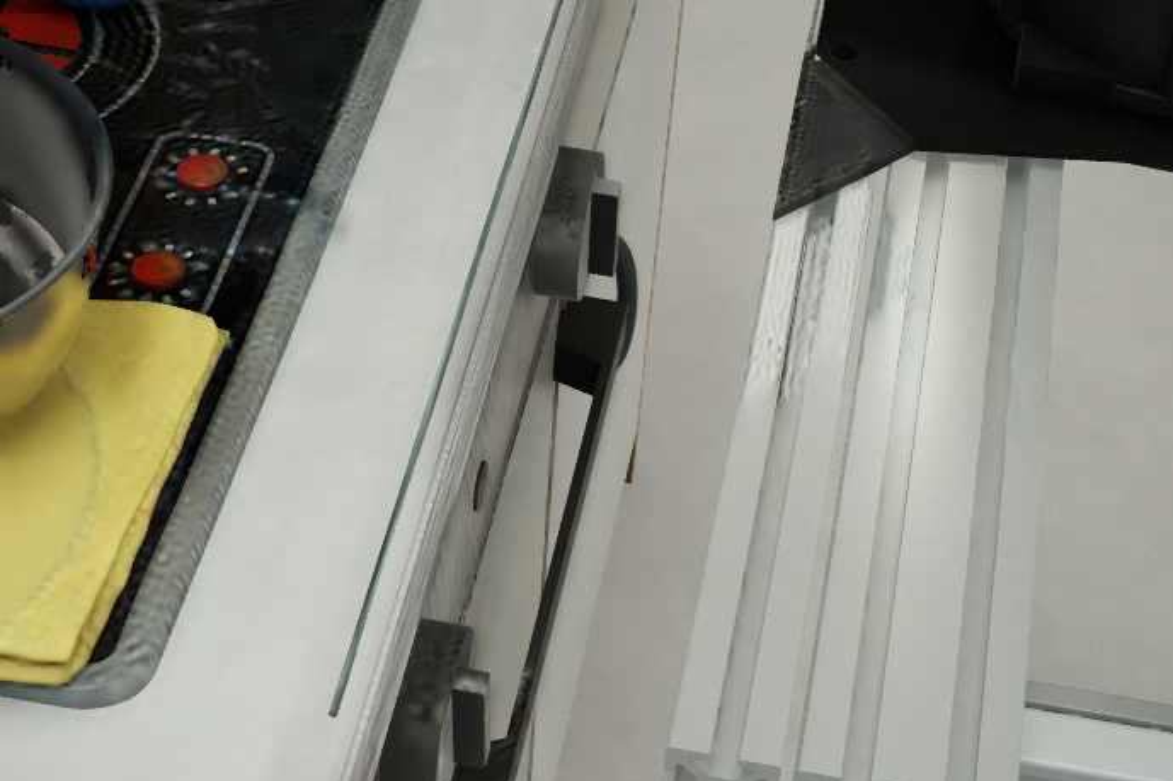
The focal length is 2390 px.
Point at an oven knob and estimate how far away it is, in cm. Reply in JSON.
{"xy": [574, 232], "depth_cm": 64.7}
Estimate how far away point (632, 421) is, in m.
1.178
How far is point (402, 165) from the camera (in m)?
0.589
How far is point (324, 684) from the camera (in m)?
0.476
